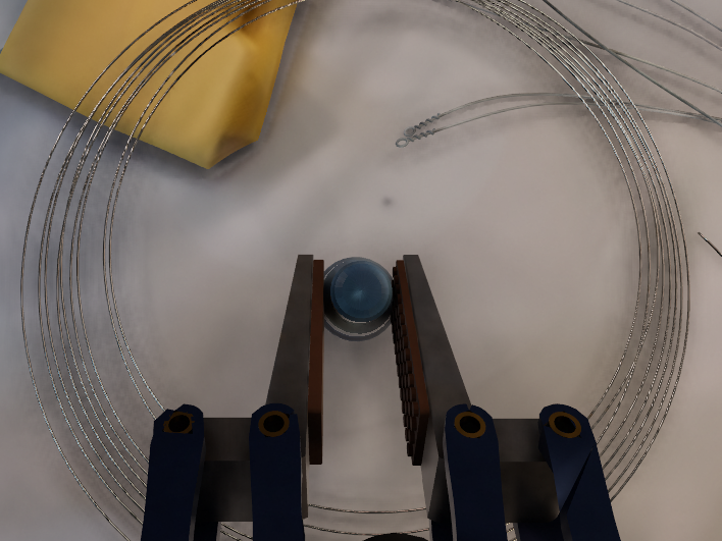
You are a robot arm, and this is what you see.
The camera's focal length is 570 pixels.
(1) Based on this wrist cam shot, is the thin wire near (697,109) left of where the TCP is now? Return JSON.
Solution: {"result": false}
(2) How far must you still advance to be level with the thin wire near (697,109) (cm)? Return JSON.
Solution: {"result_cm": 6.3}
